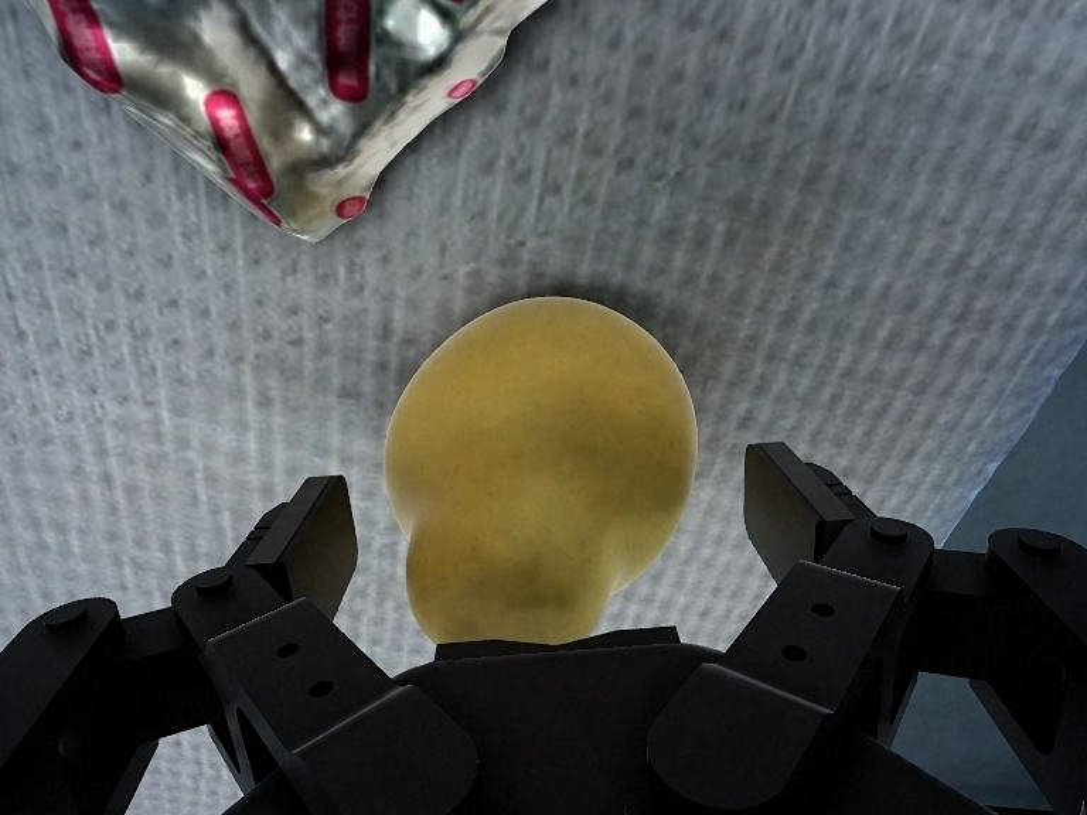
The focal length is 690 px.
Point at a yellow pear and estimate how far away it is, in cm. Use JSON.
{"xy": [544, 433], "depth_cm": 13.4}
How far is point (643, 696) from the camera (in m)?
0.08
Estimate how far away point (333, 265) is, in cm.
17.3
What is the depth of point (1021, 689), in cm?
9.7
